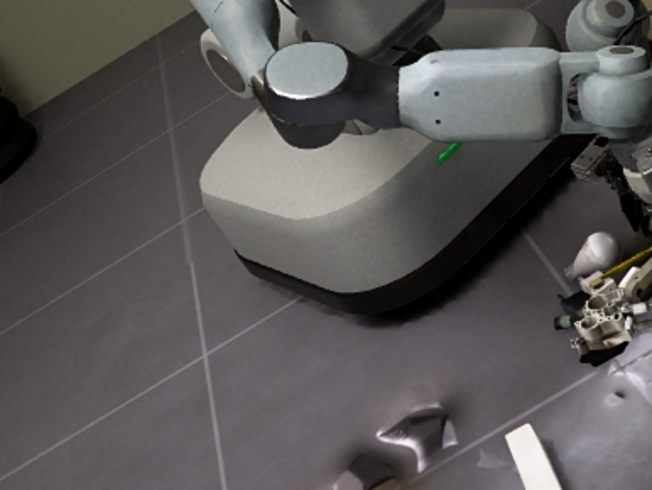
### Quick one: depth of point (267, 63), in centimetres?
Approx. 134 cm

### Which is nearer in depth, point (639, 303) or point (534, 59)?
Point (534, 59)

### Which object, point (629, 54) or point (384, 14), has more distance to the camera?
Point (384, 14)

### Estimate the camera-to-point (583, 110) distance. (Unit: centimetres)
Approx. 131 cm

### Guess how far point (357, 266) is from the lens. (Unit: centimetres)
Approx. 182 cm

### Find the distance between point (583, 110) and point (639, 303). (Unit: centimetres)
Approx. 41 cm

